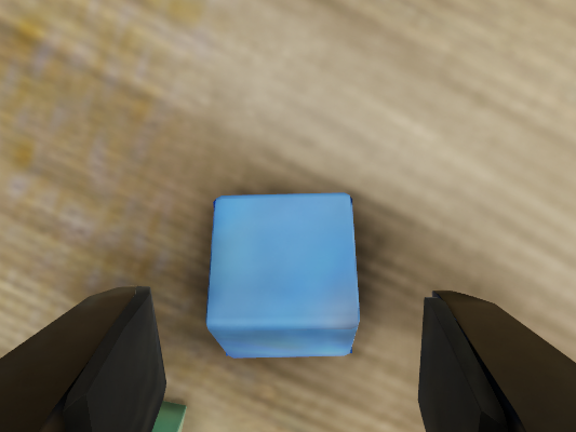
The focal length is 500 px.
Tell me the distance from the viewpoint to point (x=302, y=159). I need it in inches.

4.2 inches.

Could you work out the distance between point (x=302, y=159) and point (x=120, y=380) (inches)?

2.2 inches.

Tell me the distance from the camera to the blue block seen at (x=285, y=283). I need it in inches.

3.9 inches.

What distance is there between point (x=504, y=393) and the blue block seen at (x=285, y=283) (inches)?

1.9 inches.

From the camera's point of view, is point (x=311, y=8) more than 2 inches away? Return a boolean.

True

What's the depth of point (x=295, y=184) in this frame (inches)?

4.3 inches.

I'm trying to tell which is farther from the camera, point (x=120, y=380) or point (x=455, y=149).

Point (x=455, y=149).

